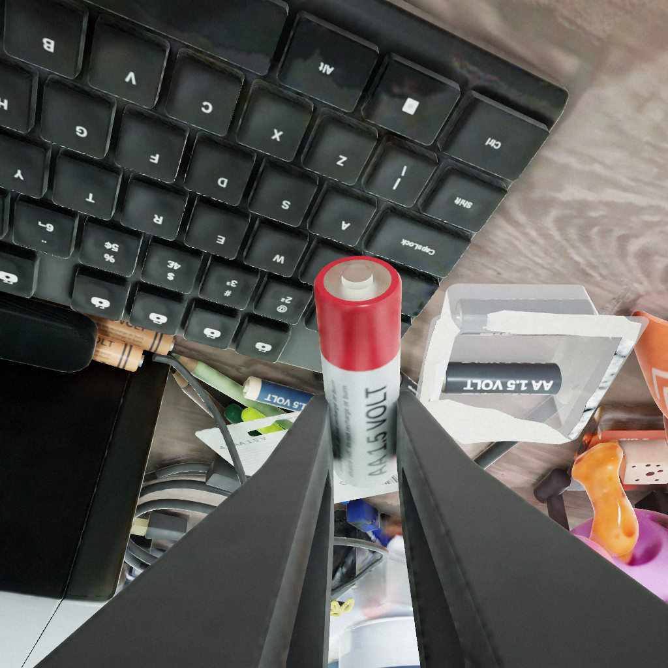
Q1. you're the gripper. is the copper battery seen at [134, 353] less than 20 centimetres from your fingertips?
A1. yes

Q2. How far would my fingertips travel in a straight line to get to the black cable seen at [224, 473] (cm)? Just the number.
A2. 20.4

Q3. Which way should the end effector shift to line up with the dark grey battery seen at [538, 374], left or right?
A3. right

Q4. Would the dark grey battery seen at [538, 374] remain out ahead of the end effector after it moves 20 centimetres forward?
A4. no

